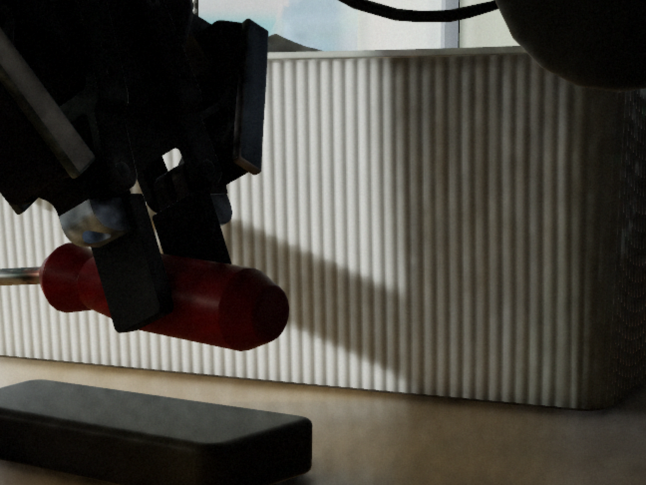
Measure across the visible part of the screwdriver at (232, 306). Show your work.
Real size ≈ 3.6 cm
Edges: (171, 293), (287, 318)
Apparent size = sqrt((287 - 171)^2 + (318 - 293)^2) = 119 px
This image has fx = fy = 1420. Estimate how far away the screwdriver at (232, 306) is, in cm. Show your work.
Depth = focal length * real size / apparent size = 1420 * 3.6 / 119 = 43.0 cm
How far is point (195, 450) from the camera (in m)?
0.473
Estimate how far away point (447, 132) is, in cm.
63.4
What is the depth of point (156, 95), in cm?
46.0
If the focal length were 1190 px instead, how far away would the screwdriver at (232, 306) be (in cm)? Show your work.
Depth = focal length * real size / apparent size = 1190 * 3.6 / 119 = 36.0 cm
